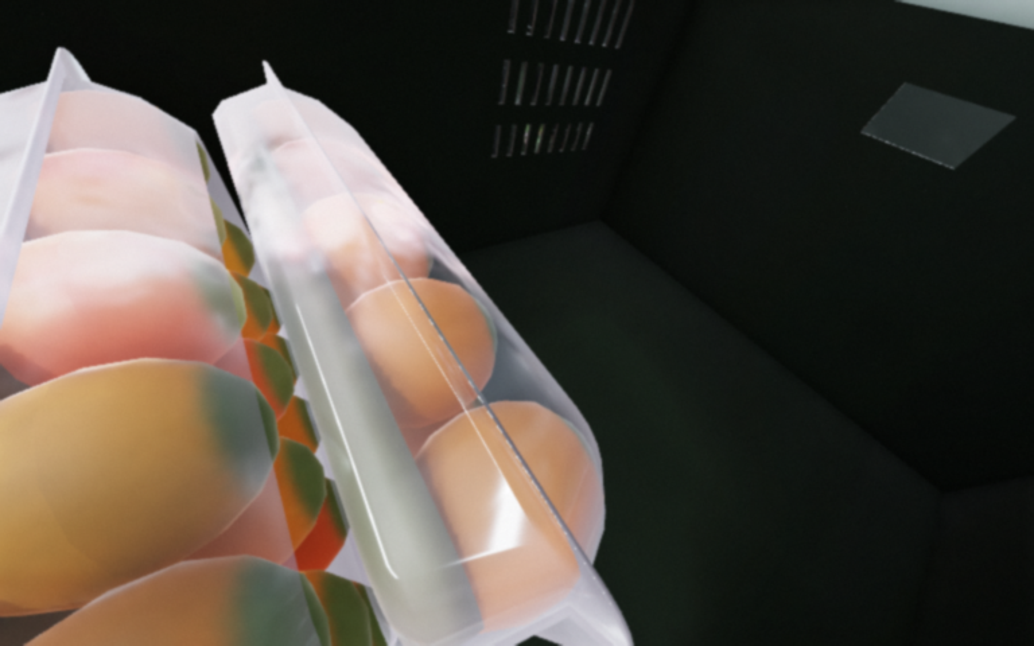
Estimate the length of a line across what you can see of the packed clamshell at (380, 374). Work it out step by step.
Physical span ~ 5.0 cm
Edges: (304, 399), (516, 331)
Span in pixels = sqrt((516 - 304)**2 + (399 - 331)**2) = 223 px
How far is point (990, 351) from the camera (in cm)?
19.9
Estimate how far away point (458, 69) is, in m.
0.196
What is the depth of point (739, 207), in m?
0.281
